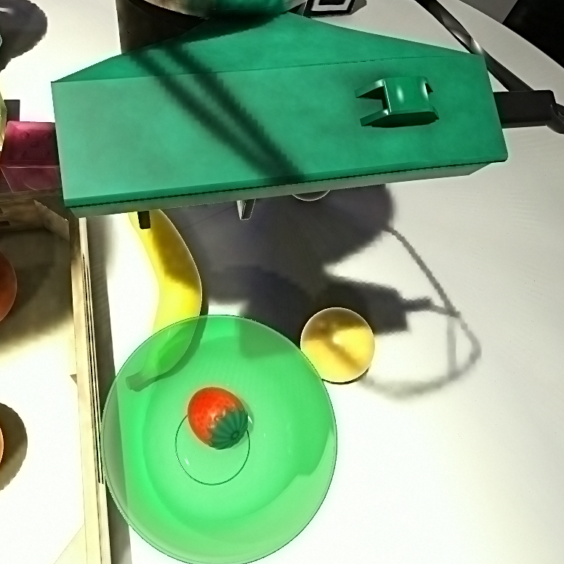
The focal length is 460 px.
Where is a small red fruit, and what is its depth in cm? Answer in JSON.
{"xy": [212, 405], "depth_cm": 33.7}
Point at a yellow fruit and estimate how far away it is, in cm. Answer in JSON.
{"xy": [333, 330], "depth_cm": 36.4}
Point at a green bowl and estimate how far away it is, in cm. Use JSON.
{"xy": [299, 452], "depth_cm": 33.5}
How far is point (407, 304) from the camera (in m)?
0.446
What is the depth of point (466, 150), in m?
0.140
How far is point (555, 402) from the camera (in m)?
0.413
